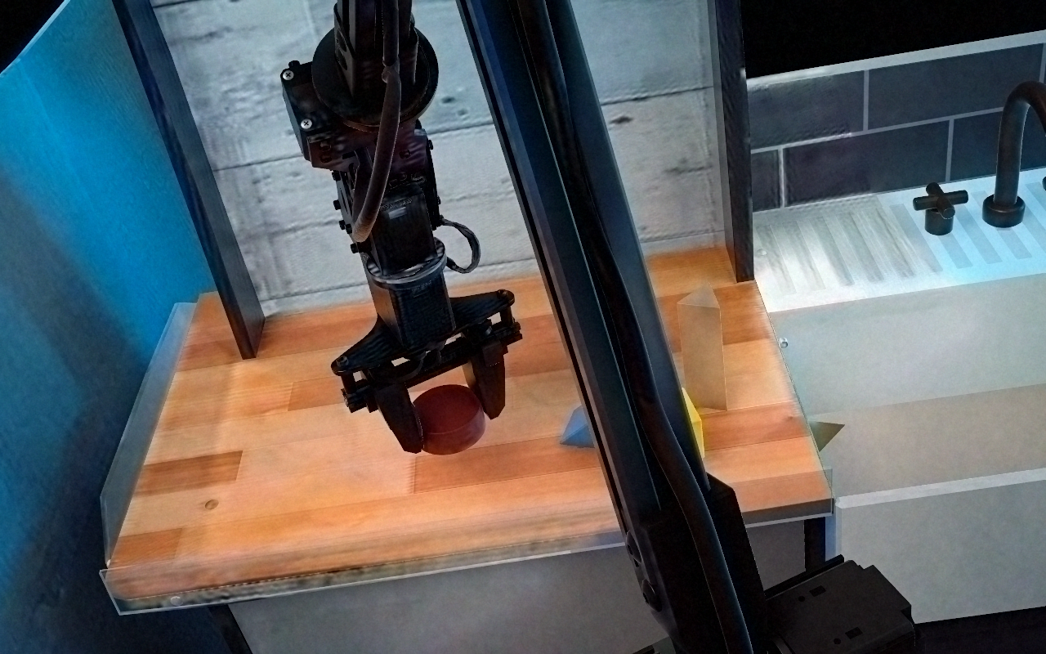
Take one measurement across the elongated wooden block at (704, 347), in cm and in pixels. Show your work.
Physical size ≈ 2.5 cm
Endpoints: (681, 350), (723, 346)
Size in pixels = √((723 - 681)² + (350 - 346)²) = 42 px
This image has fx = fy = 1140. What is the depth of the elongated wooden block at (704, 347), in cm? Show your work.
Depth = focal length · physical size / size in pixels = 1140 · 2.5 / 42 = 67.9 cm
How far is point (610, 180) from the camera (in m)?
0.26
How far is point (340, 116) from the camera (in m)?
0.44
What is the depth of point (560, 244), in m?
0.26
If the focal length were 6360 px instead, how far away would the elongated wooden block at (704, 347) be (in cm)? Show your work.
Depth = focal length · physical size / size in pixels = 6360 · 2.5 / 42 = 378.6 cm
